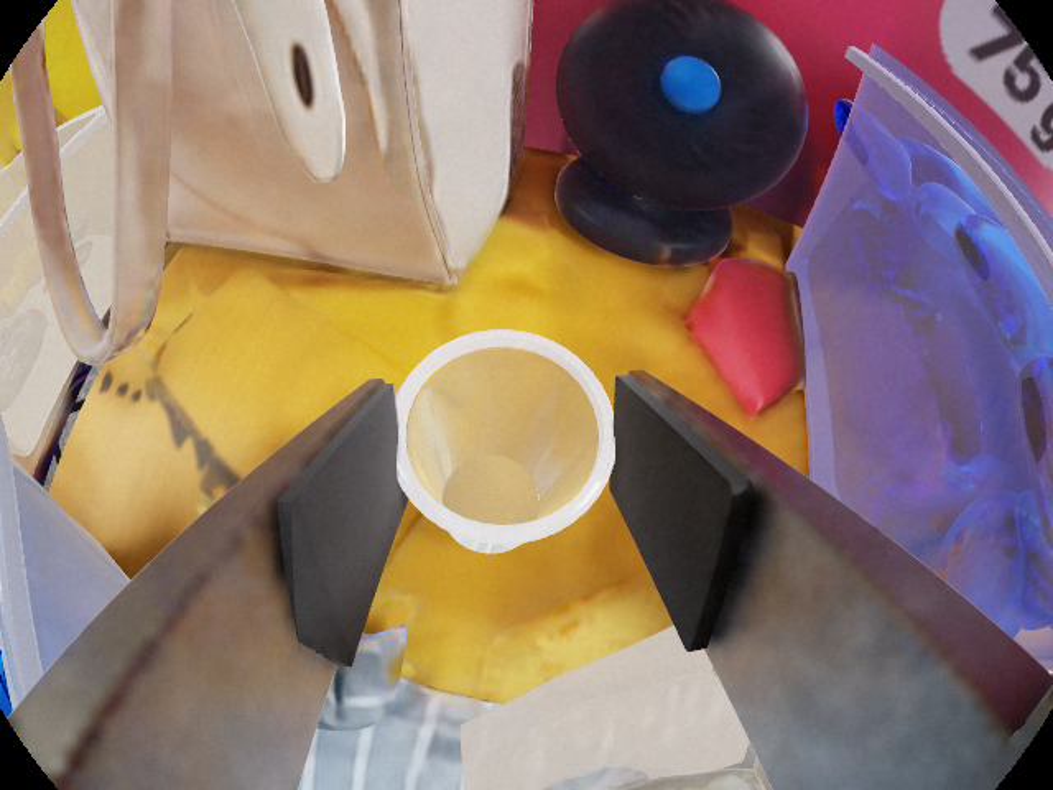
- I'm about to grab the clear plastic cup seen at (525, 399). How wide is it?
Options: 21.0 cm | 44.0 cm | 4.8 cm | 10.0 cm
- 4.8 cm
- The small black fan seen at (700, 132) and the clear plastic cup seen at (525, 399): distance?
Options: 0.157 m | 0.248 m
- 0.157 m
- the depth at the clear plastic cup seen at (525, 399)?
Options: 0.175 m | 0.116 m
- 0.116 m
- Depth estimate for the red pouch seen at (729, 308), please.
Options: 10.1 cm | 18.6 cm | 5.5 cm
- 18.6 cm
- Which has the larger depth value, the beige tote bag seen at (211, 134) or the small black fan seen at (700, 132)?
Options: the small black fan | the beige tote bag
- the small black fan
